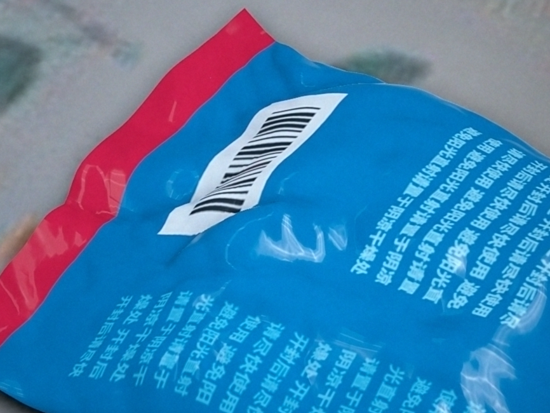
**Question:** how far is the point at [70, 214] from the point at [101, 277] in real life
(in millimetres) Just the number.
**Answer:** 23

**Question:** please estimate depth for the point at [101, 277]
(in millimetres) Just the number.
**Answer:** 623

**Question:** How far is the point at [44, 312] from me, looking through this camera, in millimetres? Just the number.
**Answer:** 625

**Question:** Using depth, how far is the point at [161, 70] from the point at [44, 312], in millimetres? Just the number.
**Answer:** 80

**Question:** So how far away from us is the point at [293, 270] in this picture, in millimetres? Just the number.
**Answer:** 608

